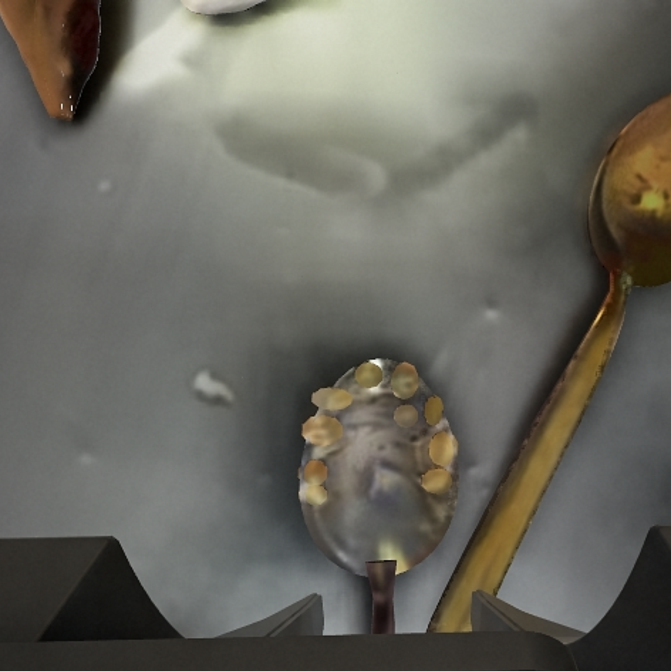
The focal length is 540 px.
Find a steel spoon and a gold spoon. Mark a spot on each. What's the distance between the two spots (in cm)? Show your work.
Steel spoon: at (405, 471), depth ~ 16.8 cm
Gold spoon: at (654, 176), depth ~ 18.1 cm
Difference in the image plane ~ 12.6 cm
Depth difference = 18.1 - 16.8 = 1.3 cm
Total distance = sqrt(difference in the image plane**2 + depth difference**2) = sqrt(12.6**2 + 1.3**2) = 12.7 cm
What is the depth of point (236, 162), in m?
0.160
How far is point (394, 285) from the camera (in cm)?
16.9
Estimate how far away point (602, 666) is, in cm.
6.4
